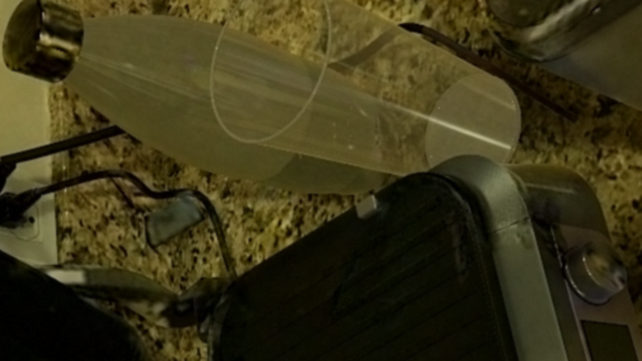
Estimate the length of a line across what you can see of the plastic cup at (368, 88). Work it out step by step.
Actual size ~ 8.7 cm
Edge pixels: (326, 159), (404, 29)
Size in pixels = sqrt((404 - 326)**2 + (159 - 29)**2) = 152 px
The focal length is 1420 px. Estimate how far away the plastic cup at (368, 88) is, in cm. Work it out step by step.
Distance = focal length * actual size / size in pixels = 1420 * 8.7 / 152 = 81.3 cm
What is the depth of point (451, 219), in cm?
77.2
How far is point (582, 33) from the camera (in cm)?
60.4
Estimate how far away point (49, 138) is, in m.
1.095
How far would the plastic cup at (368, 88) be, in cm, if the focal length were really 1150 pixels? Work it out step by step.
Distance = focal length * actual size / size in pixels = 1150 * 8.7 / 152 = 65.8 cm
